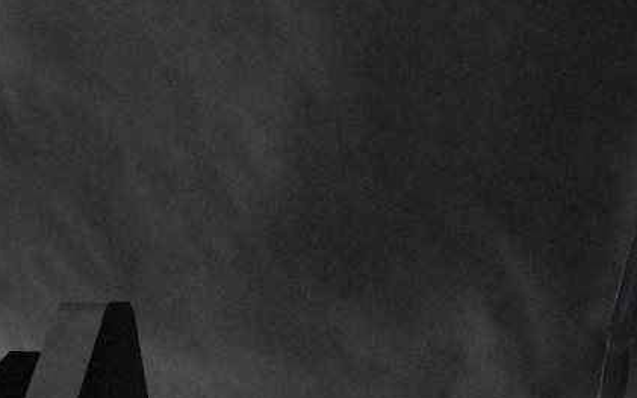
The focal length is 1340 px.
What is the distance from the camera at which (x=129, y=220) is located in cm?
20.0

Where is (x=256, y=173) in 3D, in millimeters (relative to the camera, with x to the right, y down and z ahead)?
(-8, -3, 168)

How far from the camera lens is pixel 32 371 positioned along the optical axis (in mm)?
137

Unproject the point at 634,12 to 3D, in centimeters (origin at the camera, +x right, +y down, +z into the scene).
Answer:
(2.7, -1.6, 11.4)

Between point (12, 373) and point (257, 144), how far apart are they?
0.04 m

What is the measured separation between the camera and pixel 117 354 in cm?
13.6

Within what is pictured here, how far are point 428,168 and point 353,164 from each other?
1.4 cm

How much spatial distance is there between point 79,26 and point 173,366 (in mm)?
51

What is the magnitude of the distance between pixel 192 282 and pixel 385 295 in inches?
1.72

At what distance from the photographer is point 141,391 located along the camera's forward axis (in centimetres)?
14.7

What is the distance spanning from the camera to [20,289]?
0.23 meters

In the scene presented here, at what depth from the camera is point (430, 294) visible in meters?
0.14

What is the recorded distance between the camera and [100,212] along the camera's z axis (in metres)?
0.20

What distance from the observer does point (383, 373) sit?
0.16 meters

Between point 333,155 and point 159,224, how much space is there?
5.1 centimetres

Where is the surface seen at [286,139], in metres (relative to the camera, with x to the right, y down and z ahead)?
(-0.004, -0.007, 0.158)

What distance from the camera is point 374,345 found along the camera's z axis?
0.523ft

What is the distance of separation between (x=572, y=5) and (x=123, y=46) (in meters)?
0.08
